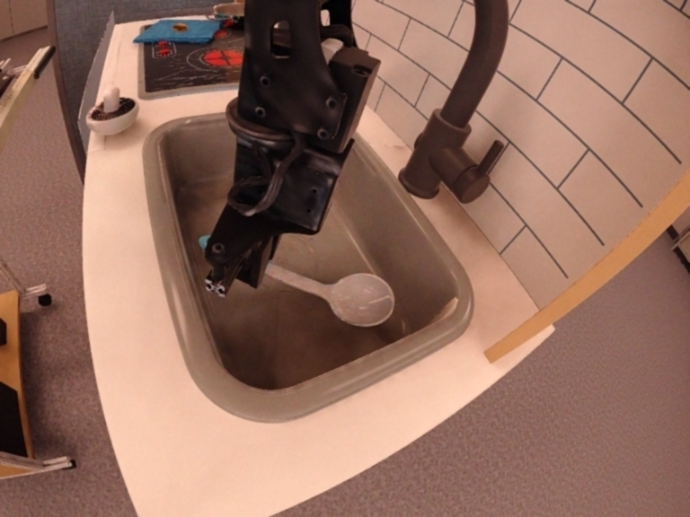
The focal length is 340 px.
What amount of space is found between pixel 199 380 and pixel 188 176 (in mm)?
208

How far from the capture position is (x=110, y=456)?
523 mm

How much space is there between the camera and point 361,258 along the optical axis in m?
0.287

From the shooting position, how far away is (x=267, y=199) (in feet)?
0.381

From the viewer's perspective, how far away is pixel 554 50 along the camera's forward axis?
159 mm

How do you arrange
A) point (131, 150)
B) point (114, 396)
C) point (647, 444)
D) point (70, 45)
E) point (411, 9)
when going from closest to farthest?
point (114, 396) < point (131, 150) < point (411, 9) < point (70, 45) < point (647, 444)

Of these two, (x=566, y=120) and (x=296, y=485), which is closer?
(x=296, y=485)

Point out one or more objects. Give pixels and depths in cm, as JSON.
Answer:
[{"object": "silver metal pan", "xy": [227, 17], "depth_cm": 36.9}, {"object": "tap", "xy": [473, 175], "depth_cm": 21.1}, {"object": "utensil", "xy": [354, 300], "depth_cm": 22.0}, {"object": "blue cloth", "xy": [157, 35], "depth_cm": 33.1}]

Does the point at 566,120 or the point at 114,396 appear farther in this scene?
the point at 566,120

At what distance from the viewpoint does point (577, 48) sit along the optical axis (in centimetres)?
14.5

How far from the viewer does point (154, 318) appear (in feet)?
0.482

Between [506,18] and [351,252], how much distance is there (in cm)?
21.7

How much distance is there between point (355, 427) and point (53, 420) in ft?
2.741

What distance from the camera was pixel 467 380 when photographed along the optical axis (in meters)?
0.174

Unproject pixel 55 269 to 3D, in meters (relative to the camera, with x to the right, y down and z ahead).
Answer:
(-0.843, 0.033, 0.722)

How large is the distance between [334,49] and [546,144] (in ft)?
0.558

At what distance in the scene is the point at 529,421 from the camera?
850mm

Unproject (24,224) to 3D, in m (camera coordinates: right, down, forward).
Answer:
(-1.069, -0.112, 0.755)
